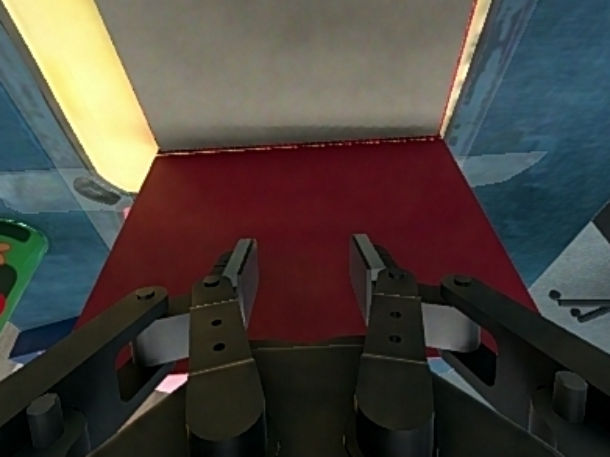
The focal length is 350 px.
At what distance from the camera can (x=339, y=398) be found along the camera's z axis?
72 mm

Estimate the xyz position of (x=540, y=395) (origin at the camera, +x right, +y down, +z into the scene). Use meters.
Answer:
(0.049, 0.033, 0.080)

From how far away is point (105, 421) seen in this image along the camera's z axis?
0.299 ft

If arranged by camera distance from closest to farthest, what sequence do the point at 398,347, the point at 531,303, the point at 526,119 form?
the point at 398,347
the point at 531,303
the point at 526,119

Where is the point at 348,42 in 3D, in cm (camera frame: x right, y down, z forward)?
(2.7, -11.6, 20.1)

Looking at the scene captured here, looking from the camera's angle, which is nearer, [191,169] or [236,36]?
[236,36]

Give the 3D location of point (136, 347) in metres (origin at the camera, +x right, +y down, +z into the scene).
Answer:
(-0.049, 0.032, 0.108)

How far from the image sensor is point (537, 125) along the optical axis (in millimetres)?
275

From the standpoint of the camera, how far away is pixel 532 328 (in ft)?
0.288

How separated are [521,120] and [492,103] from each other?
0.114ft

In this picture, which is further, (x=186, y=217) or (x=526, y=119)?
(x=526, y=119)

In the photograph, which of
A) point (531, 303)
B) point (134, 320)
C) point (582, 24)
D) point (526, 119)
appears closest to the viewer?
point (134, 320)

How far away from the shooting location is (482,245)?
201 mm

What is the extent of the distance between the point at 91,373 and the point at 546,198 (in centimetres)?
39.6

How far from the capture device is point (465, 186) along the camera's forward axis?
0.230 meters

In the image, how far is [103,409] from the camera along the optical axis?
90mm

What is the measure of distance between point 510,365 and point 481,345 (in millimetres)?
25

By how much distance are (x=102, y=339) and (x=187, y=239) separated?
4.93 inches

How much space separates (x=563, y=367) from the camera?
7.6 centimetres

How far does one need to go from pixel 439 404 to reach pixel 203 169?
221 millimetres

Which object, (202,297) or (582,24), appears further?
(582,24)

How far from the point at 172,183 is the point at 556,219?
384 mm

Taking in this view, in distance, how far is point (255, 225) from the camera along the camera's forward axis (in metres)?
0.216
